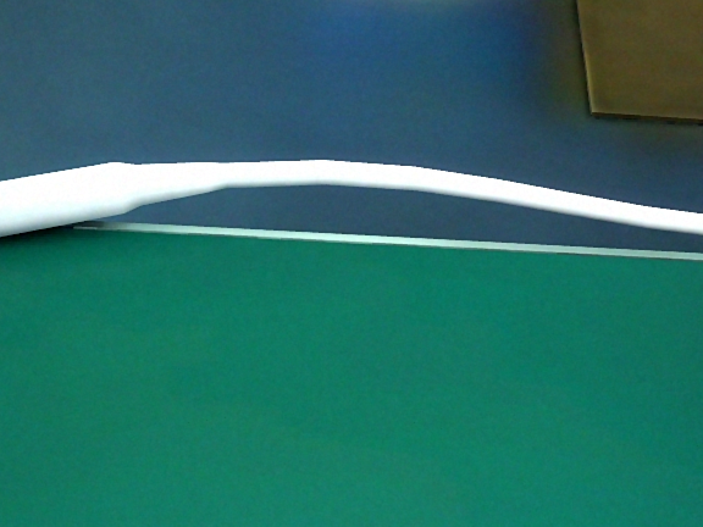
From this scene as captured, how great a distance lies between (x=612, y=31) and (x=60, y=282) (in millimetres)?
1337

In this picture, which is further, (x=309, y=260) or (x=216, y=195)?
(x=216, y=195)

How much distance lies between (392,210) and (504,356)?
3.708 feet

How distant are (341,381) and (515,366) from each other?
0.027 metres

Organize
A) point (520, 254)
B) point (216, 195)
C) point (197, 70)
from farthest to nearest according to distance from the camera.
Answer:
point (197, 70) → point (216, 195) → point (520, 254)

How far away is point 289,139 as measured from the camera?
1.421m

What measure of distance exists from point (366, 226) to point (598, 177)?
21.8cm

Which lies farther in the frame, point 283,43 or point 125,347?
point 283,43

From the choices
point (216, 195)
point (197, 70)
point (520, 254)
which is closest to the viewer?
point (520, 254)

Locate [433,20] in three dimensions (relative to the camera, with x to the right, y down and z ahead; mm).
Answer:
(78, -231, 1537)

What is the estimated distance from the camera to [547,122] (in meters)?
1.463

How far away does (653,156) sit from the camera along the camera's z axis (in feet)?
4.749

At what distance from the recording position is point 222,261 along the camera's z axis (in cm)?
25.7

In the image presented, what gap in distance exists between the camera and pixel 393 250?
0.262 m

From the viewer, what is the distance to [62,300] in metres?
0.250

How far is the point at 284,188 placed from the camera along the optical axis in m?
1.384

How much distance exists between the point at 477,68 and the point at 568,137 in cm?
11.2

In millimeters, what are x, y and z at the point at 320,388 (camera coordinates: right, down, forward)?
(-5, 19, 243)

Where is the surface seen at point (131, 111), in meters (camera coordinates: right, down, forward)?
(-0.195, -0.134, 1.425)

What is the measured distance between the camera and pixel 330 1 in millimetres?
1540

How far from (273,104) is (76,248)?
1199 mm

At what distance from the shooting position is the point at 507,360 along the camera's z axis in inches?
9.84
